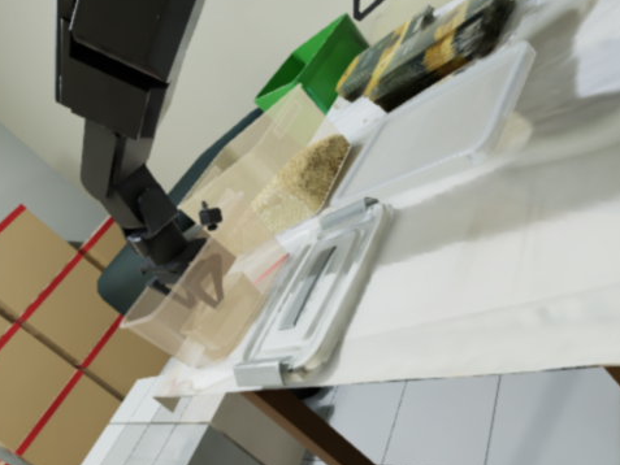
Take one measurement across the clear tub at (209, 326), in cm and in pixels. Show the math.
Physical size ≈ 22.8 cm
Opposite edges: (164, 351), (264, 223)
Apparent size = sqrt((264 - 164)^2 + (351 - 223)^2) = 162 px
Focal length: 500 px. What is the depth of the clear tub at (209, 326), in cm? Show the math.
Depth = focal length * physical size / apparent size = 500 * 22.8 / 162 = 70.4 cm
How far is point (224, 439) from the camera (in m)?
1.467
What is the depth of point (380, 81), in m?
0.862
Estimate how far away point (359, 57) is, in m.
1.205
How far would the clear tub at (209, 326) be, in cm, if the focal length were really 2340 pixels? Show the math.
Depth = focal length * physical size / apparent size = 2340 * 22.8 / 162 = 329.3 cm
